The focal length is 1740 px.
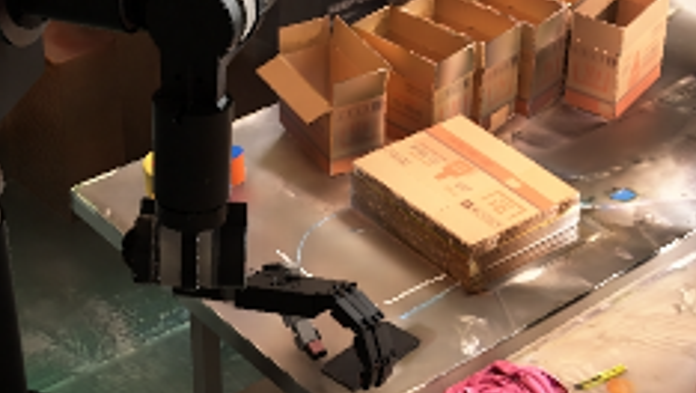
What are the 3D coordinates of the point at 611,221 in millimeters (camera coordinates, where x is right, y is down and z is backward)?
(470, 45, -3084)

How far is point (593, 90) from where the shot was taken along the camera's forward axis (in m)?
3.347

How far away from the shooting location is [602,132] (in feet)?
10.909

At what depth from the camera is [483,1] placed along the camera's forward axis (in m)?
3.451

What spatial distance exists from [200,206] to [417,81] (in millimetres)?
884

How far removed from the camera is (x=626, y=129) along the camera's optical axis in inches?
131.31

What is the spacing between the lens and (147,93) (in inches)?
164.88

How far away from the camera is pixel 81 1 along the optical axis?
2.351m

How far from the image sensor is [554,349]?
9.349 feet

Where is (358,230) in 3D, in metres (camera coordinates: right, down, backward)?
(0.018, 0.060, -3.049)

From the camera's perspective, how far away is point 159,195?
7.839ft
